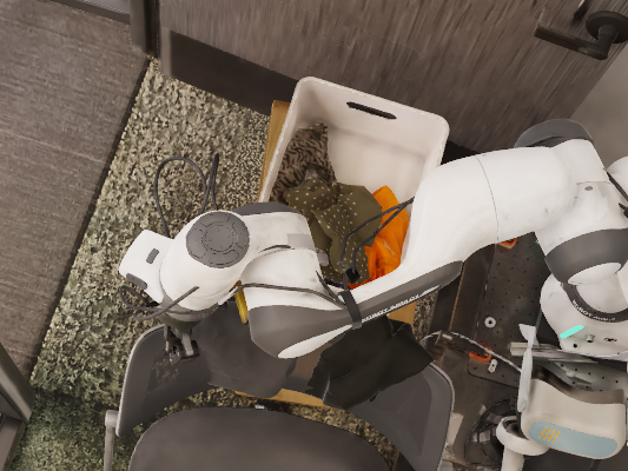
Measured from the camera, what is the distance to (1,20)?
2994mm

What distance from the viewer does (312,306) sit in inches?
52.31

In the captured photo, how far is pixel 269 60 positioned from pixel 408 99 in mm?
344

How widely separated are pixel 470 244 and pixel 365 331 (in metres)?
0.311

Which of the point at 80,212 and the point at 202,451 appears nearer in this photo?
the point at 202,451

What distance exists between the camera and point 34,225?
2.832 meters

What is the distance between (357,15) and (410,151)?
32.4cm

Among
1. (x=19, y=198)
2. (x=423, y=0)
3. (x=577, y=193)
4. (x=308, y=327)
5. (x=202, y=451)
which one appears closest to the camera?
(x=308, y=327)

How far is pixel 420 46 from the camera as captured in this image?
238.8cm

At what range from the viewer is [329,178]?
2138mm

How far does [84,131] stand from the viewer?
9.589 ft

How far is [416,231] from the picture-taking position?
1.361 metres

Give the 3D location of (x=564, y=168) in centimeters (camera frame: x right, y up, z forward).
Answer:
(29.7, 7.9, 136.8)

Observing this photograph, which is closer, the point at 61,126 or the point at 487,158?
the point at 487,158

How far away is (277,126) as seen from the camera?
2258 millimetres

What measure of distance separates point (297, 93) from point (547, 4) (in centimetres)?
48.0

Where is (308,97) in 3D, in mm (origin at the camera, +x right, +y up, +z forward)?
(-11, 261, 2178)

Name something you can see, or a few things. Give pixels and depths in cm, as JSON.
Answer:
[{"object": "black cloth", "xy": [354, 356], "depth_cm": 162.9}]
